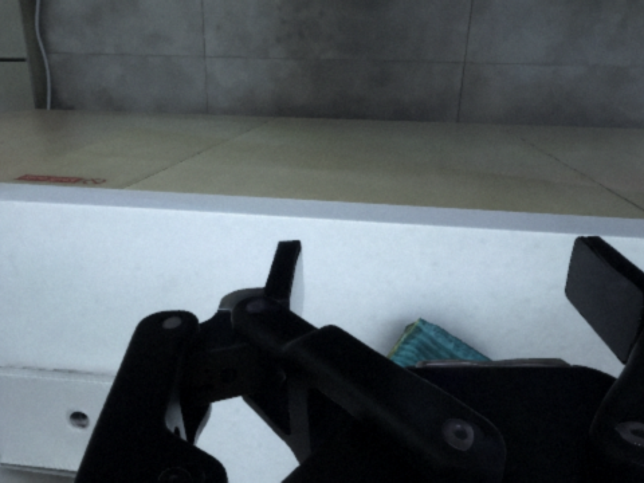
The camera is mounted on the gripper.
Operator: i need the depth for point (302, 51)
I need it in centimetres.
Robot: Roughly 112.0 centimetres.
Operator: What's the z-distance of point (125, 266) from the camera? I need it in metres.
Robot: Roughly 0.382 metres.
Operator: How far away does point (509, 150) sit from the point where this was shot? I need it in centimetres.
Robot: Roughly 72.5 centimetres.
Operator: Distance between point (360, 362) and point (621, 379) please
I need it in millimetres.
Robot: Roughly 44 millimetres.
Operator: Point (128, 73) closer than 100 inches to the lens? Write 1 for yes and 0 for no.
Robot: 1
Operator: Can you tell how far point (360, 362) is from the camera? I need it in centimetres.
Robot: Roughly 8.8 centimetres.
